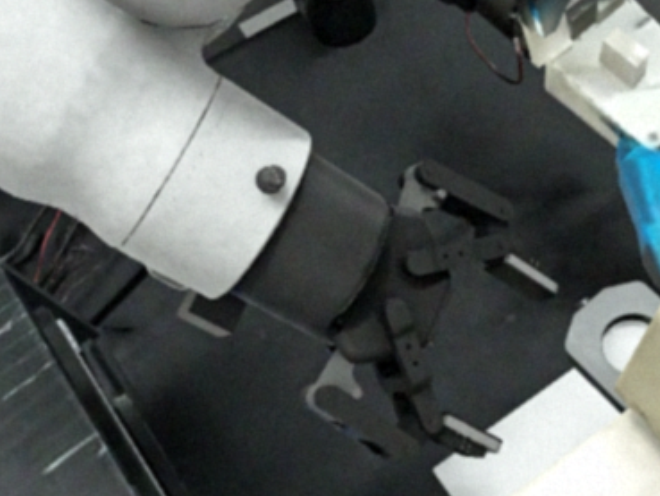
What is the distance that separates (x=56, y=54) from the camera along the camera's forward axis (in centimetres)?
30.9

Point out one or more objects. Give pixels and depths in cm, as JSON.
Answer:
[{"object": "beige microscope", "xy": [643, 378], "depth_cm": 24.2}]

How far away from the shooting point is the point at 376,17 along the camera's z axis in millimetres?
860

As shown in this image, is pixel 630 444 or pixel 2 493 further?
pixel 2 493

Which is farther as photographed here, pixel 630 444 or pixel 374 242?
pixel 374 242

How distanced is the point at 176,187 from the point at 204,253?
3.0 cm

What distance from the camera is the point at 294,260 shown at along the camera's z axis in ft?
1.136

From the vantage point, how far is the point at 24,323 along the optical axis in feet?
1.985

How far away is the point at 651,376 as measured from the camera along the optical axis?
0.236m

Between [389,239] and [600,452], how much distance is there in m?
0.164

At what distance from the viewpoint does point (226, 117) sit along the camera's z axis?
1.095ft

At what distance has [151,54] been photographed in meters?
0.335

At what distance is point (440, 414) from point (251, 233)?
0.133 m

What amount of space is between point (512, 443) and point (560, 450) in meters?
0.029

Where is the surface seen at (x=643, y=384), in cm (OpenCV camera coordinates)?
(10.0, 4.3, 24.4)

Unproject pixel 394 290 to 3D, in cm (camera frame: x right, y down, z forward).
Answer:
(3.2, 2.1, 38.6)

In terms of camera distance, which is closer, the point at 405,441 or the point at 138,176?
the point at 138,176

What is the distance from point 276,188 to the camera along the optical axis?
327mm
